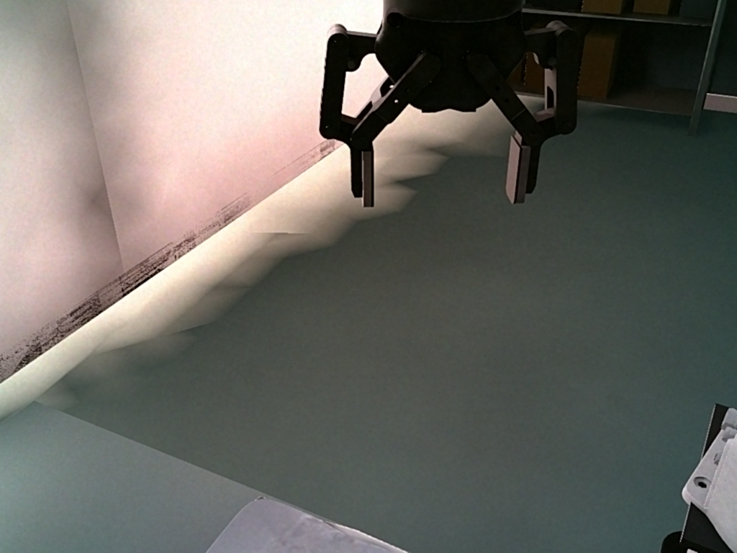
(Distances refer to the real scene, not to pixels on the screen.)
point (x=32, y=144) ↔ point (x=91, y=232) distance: 0.3 m
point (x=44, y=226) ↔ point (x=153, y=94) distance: 0.5 m
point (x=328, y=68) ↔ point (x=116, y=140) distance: 1.9 m
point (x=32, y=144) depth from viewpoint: 1.9 m
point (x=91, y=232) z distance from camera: 2.1 m
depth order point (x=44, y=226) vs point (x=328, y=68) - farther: Point (x=44, y=226)
